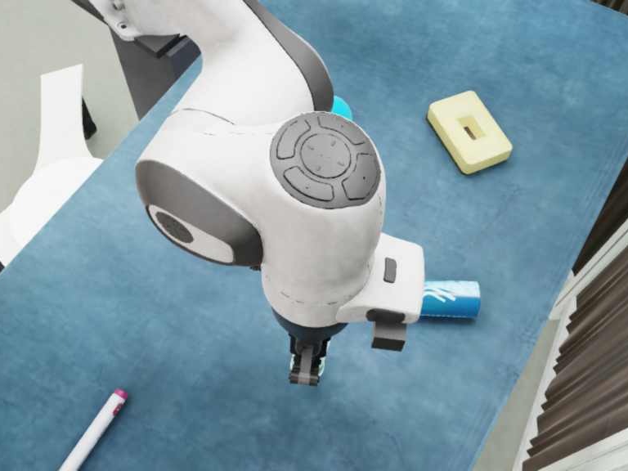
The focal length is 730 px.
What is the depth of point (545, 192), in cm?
94.7
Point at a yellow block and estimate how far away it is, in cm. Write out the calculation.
Location: (472, 134)
Opposite edges: (446, 98), (490, 165)
Size in pixels = sqrt((490 - 446)^2 + (165 - 98)^2) = 80 px
Real size ≈ 11.2 cm
Distance from the camera = focal length * real size / size in pixels = 730 * 11.2 / 80 = 102.2 cm
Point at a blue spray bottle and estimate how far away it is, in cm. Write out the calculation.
Location: (452, 295)
Opposite edges: (449, 316), (451, 280)
Size in pixels = sqrt((451 - 449)^2 + (316 - 280)^2) = 36 px
Real size ≈ 4.1 cm
Distance from the camera = focal length * real size / size in pixels = 730 * 4.1 / 36 = 83.1 cm
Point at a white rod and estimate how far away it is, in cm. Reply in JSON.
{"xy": [105, 412], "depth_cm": 78.8}
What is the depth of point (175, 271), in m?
0.890
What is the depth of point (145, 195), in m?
0.502
